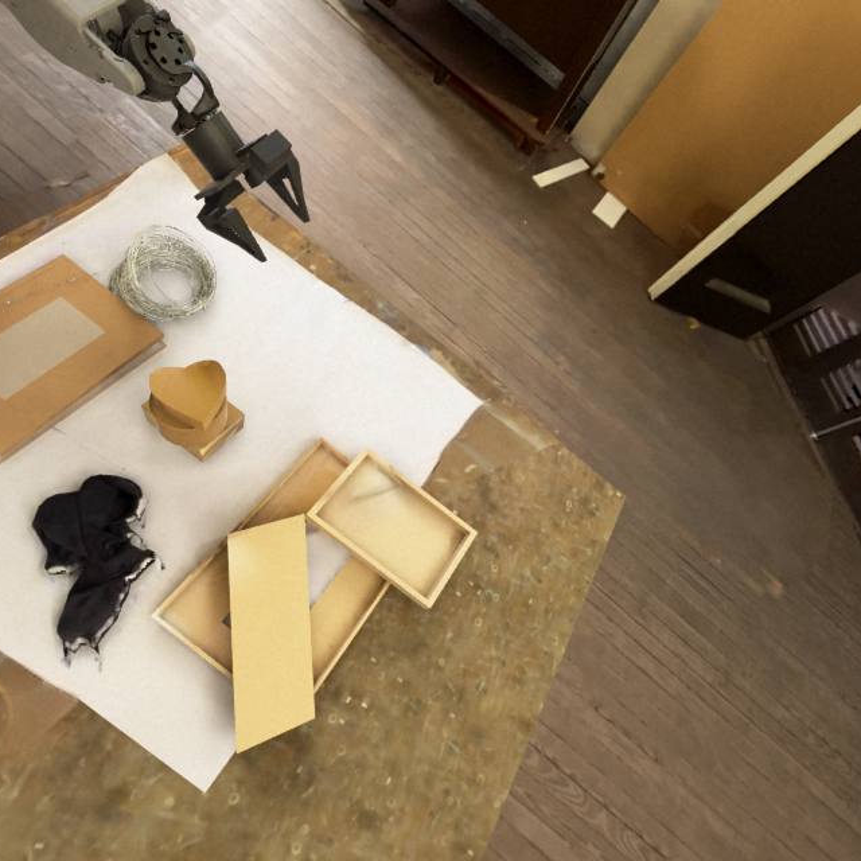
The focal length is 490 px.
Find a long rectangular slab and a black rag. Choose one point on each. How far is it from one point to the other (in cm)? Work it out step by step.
Long rectangular slab: at (273, 606), depth ≈ 57.7 cm
Black rag: at (74, 536), depth ≈ 55.3 cm
Difference across the image ≈ 23.2 cm
Depth difference = 57.7 - 55.3 = 2.4 cm
Distance = sqrt(difference across the image^2 + depth difference^2) = sqrt(23.2^2 + 2.4^2) = 23.3 cm
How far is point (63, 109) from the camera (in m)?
1.621
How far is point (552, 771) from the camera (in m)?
1.393
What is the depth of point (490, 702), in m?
0.663
